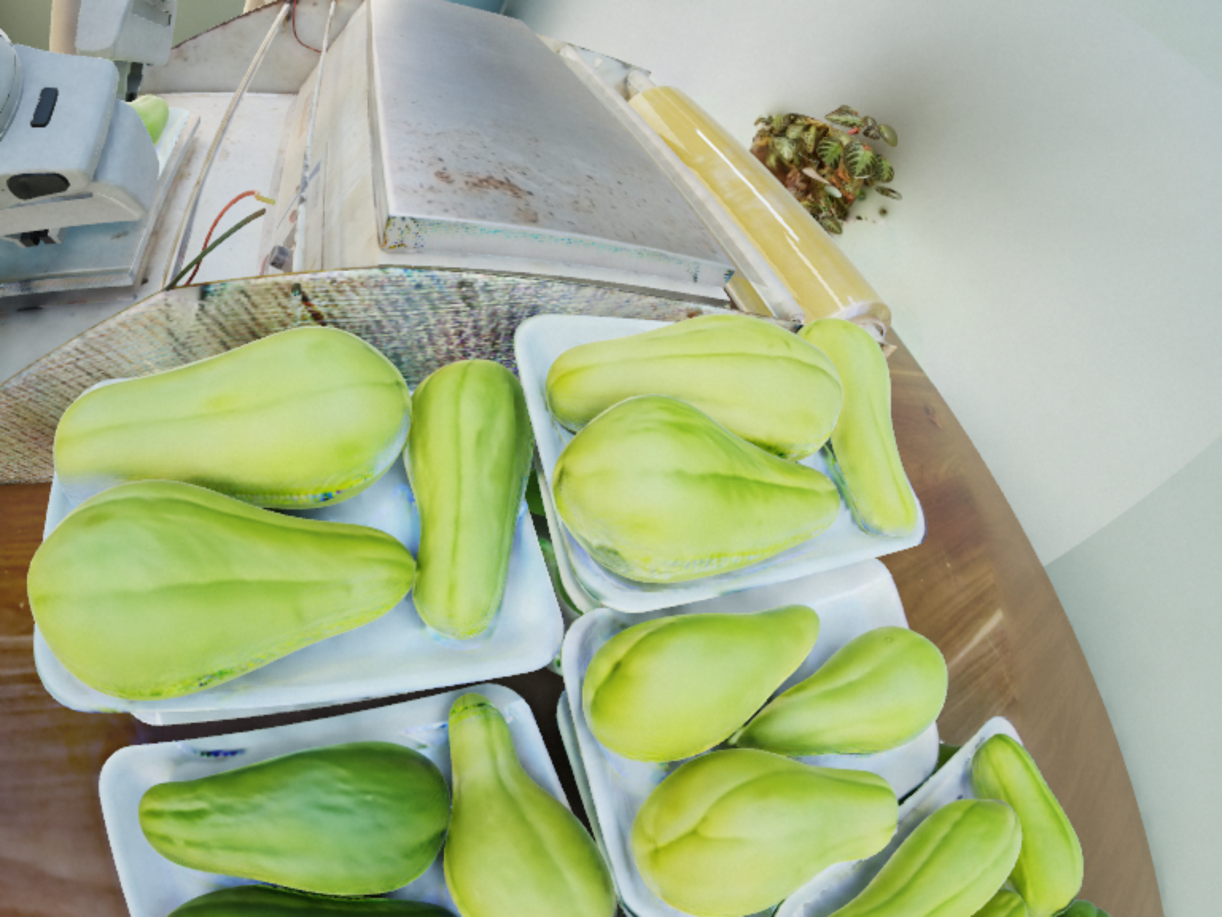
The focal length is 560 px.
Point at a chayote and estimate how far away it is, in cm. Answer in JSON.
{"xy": [460, 500], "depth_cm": 20.8}
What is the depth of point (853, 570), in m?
0.29
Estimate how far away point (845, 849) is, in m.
0.17
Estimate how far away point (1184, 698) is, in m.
0.44
